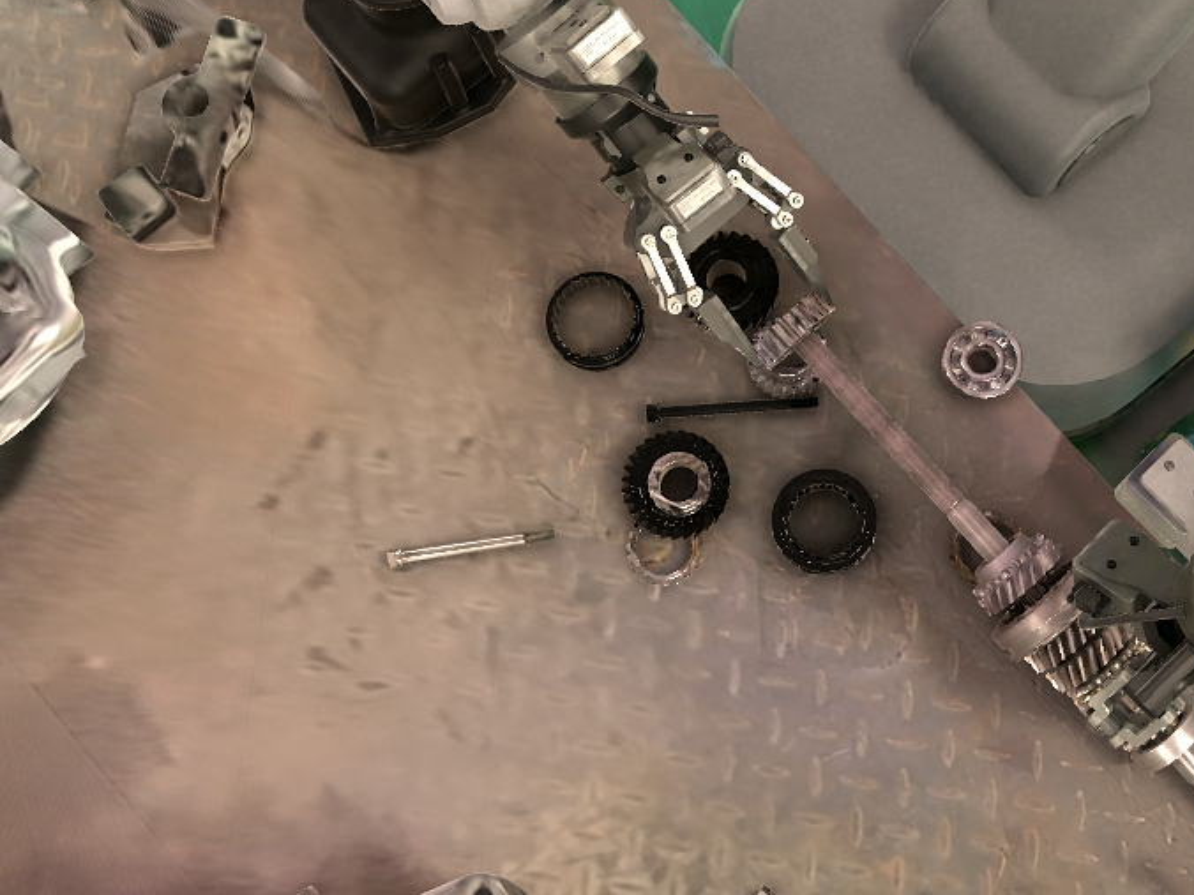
**Question:** Looking at the steel ball bearing at (961, 383), how wide is it? In meters, please. Tell me briefly.
**Answer:** Close to 0.053 m.

**Question:** How far would I have to move to get from the metal bracket at (196, 145) to the steel ball bearing at (961, 383) in a straight line? In meters, please. Tell me briefly.
**Answer:** About 0.541 m, straight-line.

**Question:** how wide is the black grooved sleeve at (866, 502), more than 0.047 m? Answer yes or no.
**Answer:** Yes

**Question:** What gripper opening do I need for the dark synchro sleeve at (576, 281)? In meters, please. Tell me briefly.
**Answer:** Best guess: 0.065 m.

**Question:** What's the z-distance of the black grooved sleeve at (866, 502) from the camera? In meters, please. Tell me briefly.
**Answer:** Around 1.093 m.

